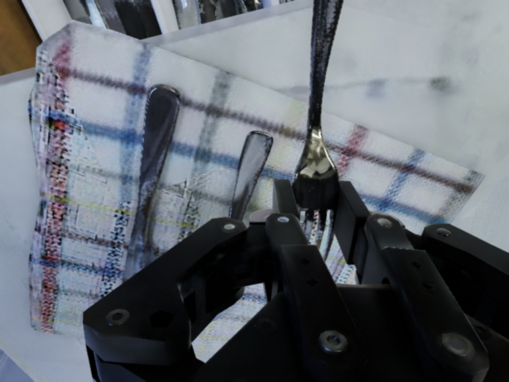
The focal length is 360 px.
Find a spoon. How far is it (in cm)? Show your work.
Position in the image: (258, 155)
Endpoints: (236, 171), (259, 179)
Apparent span = √((259 - 236)² + (179 - 171)²) = 24 px
Real span ≈ 1.6 cm
Depth = focal length · real span / apparent span = 360 · 1.6 / 24 = 24.0 cm
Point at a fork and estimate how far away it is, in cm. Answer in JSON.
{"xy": [309, 195], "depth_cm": 15.5}
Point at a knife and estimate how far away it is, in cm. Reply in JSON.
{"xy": [152, 158], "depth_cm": 21.9}
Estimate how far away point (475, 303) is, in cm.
11.9
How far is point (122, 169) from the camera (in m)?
0.227
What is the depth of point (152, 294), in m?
0.086
